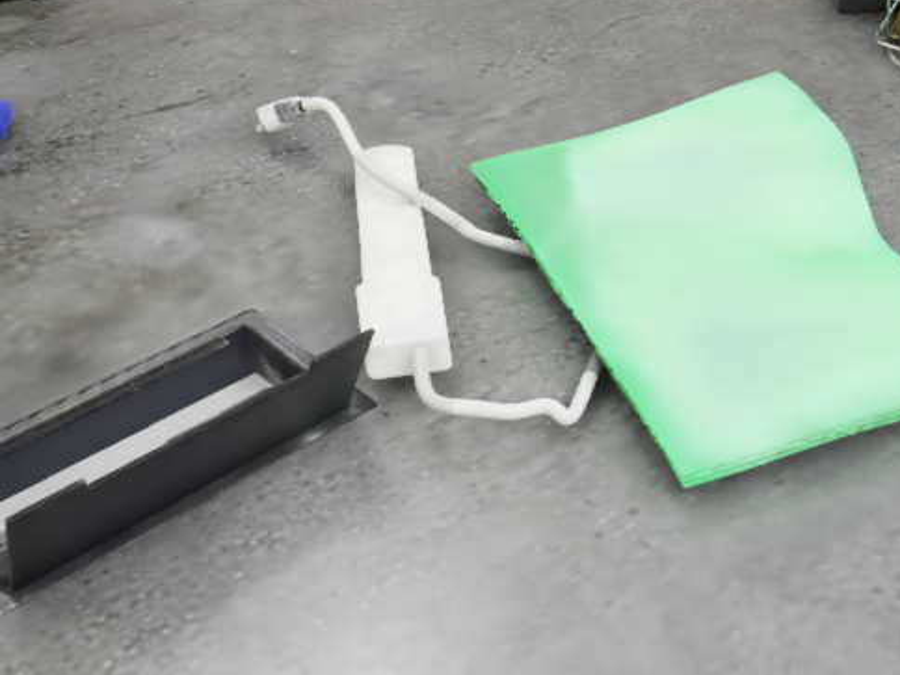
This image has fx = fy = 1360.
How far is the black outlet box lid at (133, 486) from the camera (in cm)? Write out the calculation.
Physical size ≈ 20.0 cm
Edge pixels: (7, 556), (366, 358)
Size in the image = √((366 - 7)² + (556 - 358)²) = 410 px
Depth = focal length · physical size / size in the image = 1360 · 20.0 / 410 = 66.3 cm
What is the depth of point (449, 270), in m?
0.886
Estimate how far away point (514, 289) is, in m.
0.868
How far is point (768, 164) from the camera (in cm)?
90.9
